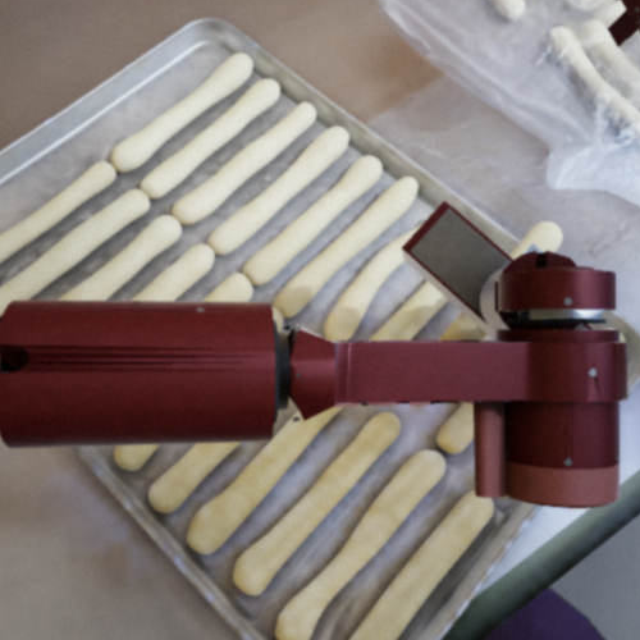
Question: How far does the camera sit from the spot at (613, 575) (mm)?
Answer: Around 1398 mm

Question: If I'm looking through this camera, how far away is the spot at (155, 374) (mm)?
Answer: Around 242 mm

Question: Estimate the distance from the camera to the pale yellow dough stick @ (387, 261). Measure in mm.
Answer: Around 677 mm

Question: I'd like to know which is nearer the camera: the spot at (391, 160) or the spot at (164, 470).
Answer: The spot at (164, 470)

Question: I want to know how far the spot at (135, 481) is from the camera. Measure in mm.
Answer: Around 596 mm

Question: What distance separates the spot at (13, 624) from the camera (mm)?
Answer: Around 549 mm

